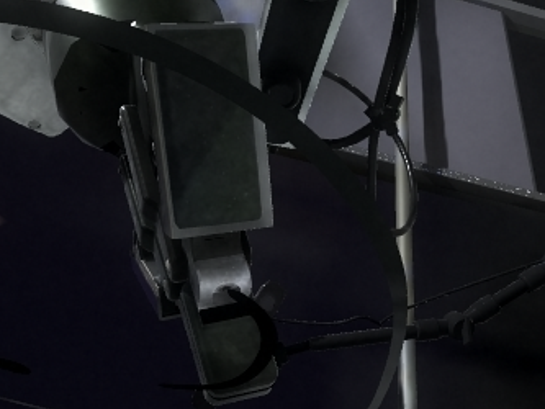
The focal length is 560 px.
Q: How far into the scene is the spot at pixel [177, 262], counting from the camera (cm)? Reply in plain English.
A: Along the camera's viewing axis, the spot at pixel [177, 262] is 17.4 centimetres out.
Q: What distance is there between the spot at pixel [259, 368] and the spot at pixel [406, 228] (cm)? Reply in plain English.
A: The distance separating the spot at pixel [259, 368] and the spot at pixel [406, 228] is roughly 30.3 centimetres.
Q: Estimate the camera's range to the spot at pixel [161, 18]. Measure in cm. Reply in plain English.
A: Looking through the camera, the spot at pixel [161, 18] is about 20.2 centimetres away.
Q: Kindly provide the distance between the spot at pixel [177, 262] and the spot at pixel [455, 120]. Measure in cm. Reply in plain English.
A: Between the spot at pixel [177, 262] and the spot at pixel [455, 120], the distance is 171.3 centimetres.
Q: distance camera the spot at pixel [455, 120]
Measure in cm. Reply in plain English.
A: The scene depth at the spot at pixel [455, 120] is 176.3 centimetres.
